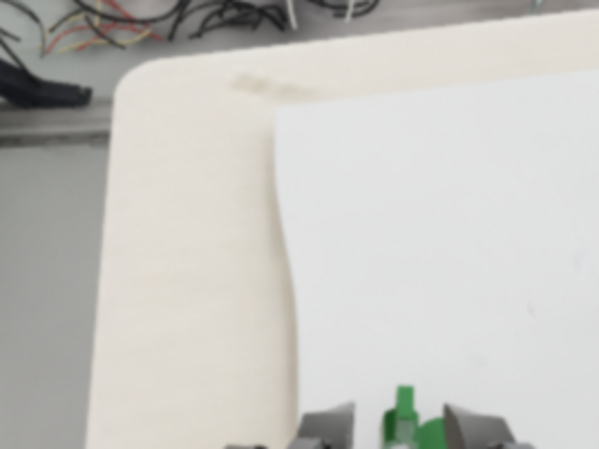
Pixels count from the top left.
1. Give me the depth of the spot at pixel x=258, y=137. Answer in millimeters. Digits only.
409
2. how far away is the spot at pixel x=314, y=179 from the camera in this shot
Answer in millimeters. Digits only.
365
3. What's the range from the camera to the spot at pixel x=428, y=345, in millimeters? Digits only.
312
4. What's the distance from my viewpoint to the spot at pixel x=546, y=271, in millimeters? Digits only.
326
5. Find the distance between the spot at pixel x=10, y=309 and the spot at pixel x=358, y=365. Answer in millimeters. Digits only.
880
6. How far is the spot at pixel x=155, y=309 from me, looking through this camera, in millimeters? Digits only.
354
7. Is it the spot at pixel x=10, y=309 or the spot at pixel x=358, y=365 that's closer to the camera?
spot at pixel x=358, y=365
